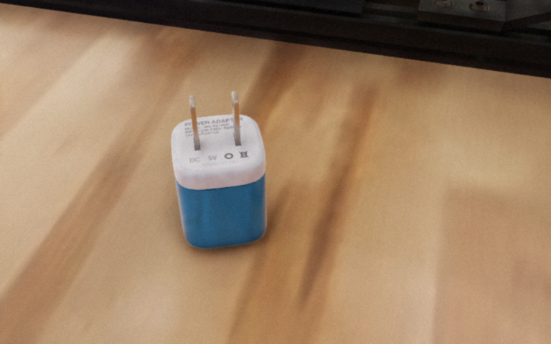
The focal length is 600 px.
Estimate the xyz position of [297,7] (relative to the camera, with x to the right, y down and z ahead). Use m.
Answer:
(0.011, -0.080, 0.291)

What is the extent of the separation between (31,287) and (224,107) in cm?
11.0

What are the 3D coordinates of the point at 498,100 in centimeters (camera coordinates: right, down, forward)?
(9.8, -3.2, 26.3)

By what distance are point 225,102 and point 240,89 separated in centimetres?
1.2

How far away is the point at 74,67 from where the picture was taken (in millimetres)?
283

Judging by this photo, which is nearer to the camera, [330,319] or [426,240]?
[330,319]

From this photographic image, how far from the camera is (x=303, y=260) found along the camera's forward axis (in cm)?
19.6

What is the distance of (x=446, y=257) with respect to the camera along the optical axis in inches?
7.77

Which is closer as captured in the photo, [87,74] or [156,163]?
[156,163]

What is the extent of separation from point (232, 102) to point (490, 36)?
15.0cm

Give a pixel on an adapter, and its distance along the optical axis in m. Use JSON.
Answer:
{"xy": [224, 213], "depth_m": 0.188}

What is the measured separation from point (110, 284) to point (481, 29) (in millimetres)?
198

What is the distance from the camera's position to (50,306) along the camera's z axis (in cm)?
18.3

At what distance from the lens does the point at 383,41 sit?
29.1 cm

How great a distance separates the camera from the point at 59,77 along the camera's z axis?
276 mm

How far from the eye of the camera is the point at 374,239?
203 mm

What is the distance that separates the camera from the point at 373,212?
213 mm
